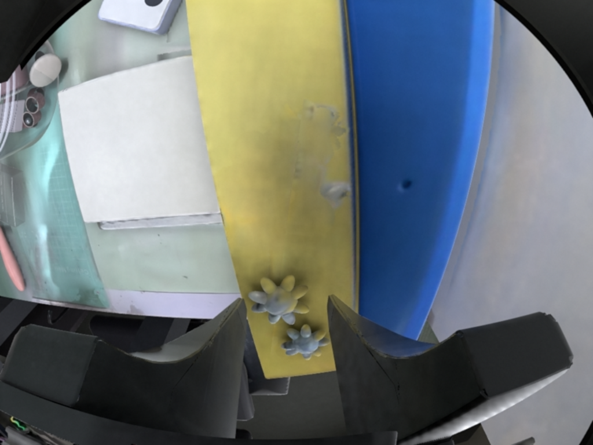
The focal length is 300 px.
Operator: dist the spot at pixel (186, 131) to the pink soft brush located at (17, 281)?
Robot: roughly 267 millimeters
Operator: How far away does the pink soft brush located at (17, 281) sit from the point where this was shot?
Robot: Depth: 222 millimeters.
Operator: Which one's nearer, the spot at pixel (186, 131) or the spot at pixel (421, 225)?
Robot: I'd say the spot at pixel (421, 225).
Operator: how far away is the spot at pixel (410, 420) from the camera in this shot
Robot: Its depth is about 46 millimeters.
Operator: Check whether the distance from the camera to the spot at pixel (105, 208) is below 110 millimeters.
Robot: no
